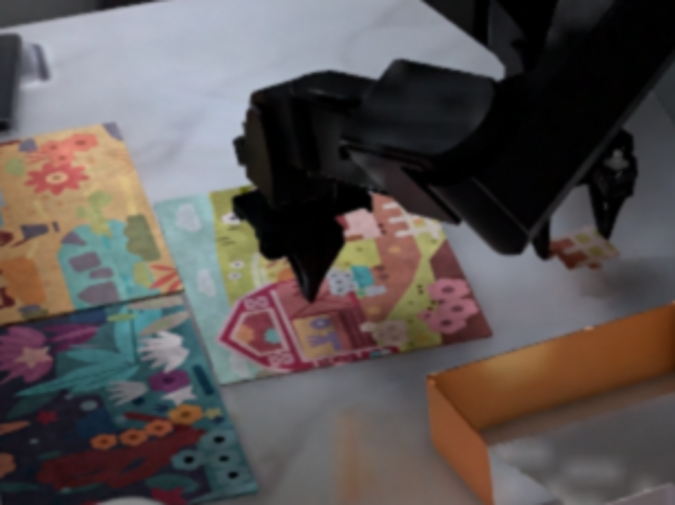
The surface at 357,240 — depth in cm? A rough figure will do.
346
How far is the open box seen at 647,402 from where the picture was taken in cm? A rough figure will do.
309
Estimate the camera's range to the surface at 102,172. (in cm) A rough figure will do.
359
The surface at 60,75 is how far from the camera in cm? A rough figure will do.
376
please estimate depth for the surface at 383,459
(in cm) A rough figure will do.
317
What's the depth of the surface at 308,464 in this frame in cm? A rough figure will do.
318
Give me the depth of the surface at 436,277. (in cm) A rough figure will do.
340
